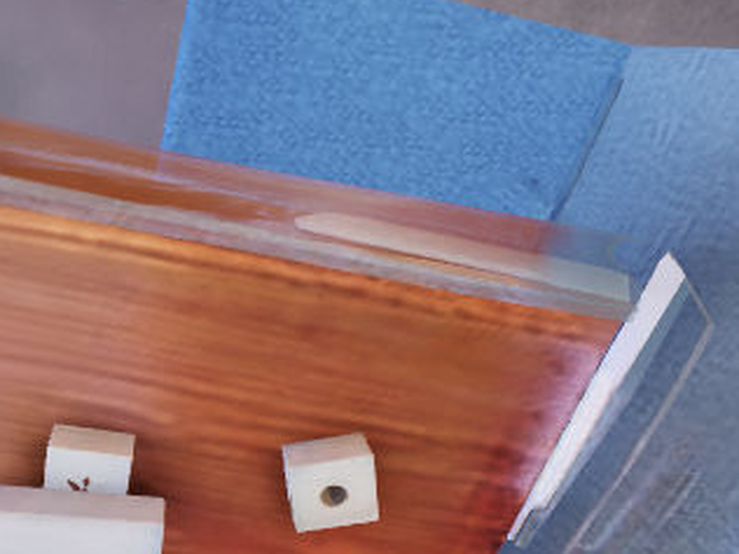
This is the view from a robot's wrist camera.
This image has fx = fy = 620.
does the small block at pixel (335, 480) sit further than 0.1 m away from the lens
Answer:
Yep
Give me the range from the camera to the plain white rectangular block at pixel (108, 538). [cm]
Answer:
18.6 cm
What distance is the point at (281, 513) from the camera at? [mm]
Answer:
238 mm
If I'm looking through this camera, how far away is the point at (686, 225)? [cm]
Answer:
43.7 cm
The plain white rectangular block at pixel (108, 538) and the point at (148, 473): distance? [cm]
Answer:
3.3 cm
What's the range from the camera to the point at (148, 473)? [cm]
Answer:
21.5 cm
